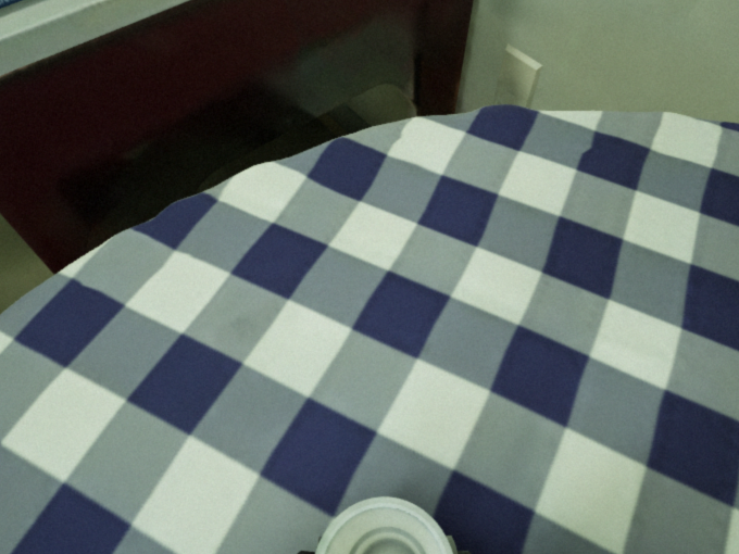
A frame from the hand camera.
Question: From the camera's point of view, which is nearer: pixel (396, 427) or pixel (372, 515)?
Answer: pixel (372, 515)

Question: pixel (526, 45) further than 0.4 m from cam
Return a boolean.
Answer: true

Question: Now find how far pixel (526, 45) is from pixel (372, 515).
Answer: 0.754 m

